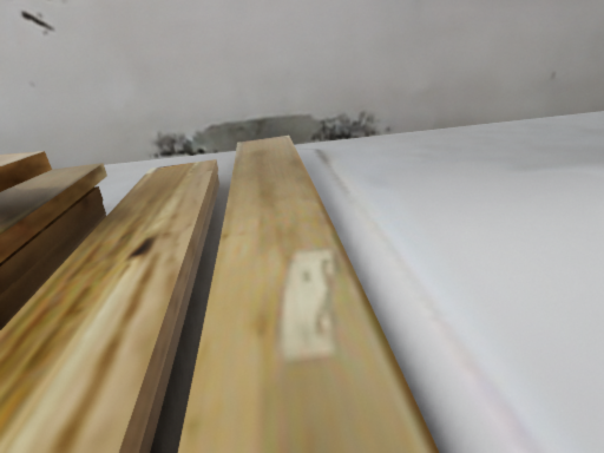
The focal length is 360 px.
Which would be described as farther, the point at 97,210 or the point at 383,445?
the point at 97,210

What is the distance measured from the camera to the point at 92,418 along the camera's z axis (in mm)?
50

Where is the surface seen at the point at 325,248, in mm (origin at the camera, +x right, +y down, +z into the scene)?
(6, 5, 87)

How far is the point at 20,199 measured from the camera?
10.6 centimetres

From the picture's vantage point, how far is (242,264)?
8.4cm

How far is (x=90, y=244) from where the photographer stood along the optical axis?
0.332ft

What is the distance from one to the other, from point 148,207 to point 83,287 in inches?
1.90

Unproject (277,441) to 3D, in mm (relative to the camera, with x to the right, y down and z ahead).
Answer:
(-3, 26, 45)

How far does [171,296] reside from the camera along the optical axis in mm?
75

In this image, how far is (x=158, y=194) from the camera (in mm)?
136

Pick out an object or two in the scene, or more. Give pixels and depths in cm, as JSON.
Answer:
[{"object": "light brown wooden stick", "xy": [33, 164], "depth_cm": 10.2}]

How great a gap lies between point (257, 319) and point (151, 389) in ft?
0.066

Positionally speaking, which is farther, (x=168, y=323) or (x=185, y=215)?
(x=185, y=215)

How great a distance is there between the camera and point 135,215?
11.9 centimetres

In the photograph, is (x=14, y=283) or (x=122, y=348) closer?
(x=122, y=348)

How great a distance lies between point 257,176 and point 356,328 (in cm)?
9.7

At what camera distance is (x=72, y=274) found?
0.285 ft
